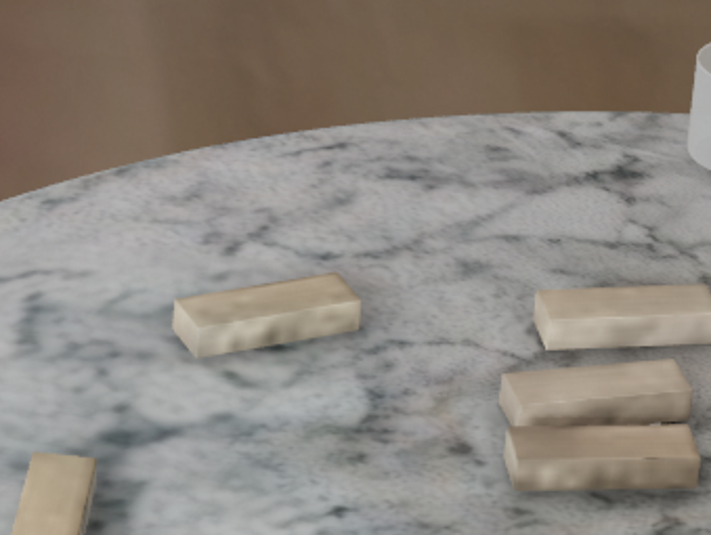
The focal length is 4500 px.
real distance the wooden block at (307,313) to the point at (412,273): 0.08 meters.
the point at (449,500) depth: 1.79 meters.
sensor-to-wooden block at (307,313) distance: 1.88 meters.
the point at (443,374) distance from viewpoint: 1.87 meters.
the point at (412,273) z-depth: 1.94 meters.
range to the point at (437,225): 1.98 meters.
the point at (537,403) range from camera: 1.82 meters.
